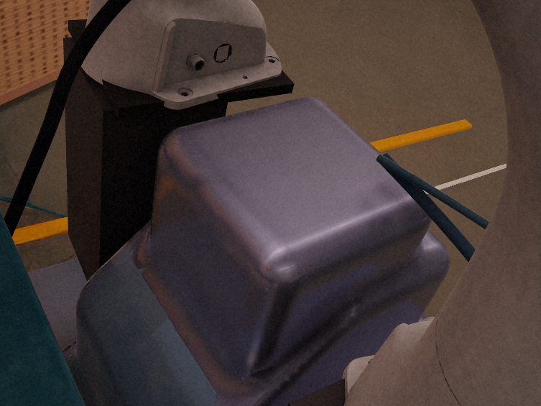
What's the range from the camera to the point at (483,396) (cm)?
25.0 centimeters
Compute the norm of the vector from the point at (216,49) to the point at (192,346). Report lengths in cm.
30.1 centimeters
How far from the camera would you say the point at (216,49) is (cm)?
62.7 centimeters
